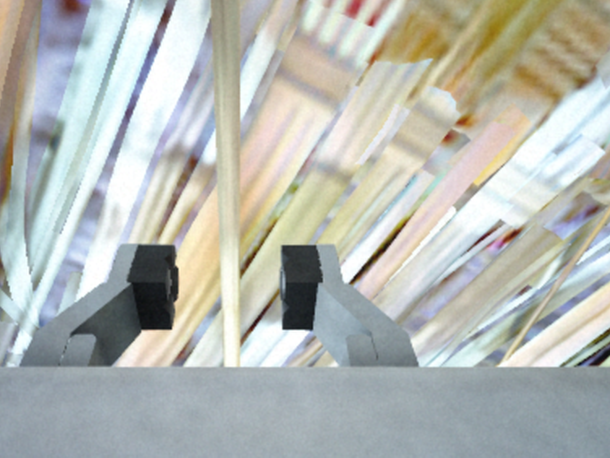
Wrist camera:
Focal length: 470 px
With respect to the gripper tips, the lateral displacement of the spot at (271, 311) is 0.6 inches to the right.
To line the gripper up with the spot at (214, 88), it needs to move 0.2 inches to the left.
From the fingertips, the distance to the pale reed strip comes to 1.6 inches.
